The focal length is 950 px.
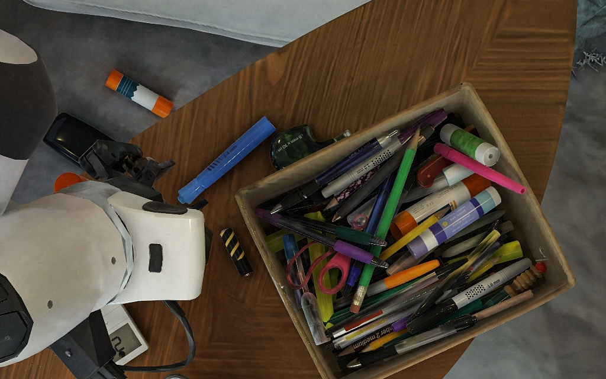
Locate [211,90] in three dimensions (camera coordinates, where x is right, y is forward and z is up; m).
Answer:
(-0.093, 0.962, 0.100)

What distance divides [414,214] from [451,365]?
15.5 cm

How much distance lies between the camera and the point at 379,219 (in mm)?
876

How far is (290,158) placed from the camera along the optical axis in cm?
92.5

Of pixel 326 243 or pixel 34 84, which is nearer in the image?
pixel 34 84

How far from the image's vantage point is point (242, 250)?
0.941 metres

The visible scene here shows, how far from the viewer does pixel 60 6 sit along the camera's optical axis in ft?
4.481

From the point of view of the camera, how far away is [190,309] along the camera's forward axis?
93.7 centimetres

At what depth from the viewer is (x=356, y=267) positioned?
0.867 metres

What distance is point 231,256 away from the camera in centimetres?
92.9

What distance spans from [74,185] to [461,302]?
37.3 cm

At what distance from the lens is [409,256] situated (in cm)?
87.9

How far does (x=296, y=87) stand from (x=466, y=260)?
0.247 metres

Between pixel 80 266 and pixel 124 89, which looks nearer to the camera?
pixel 80 266

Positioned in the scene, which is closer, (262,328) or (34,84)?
(34,84)

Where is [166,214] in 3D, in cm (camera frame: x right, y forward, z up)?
(-9.6, 67.1, -1.8)

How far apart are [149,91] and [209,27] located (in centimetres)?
15.4

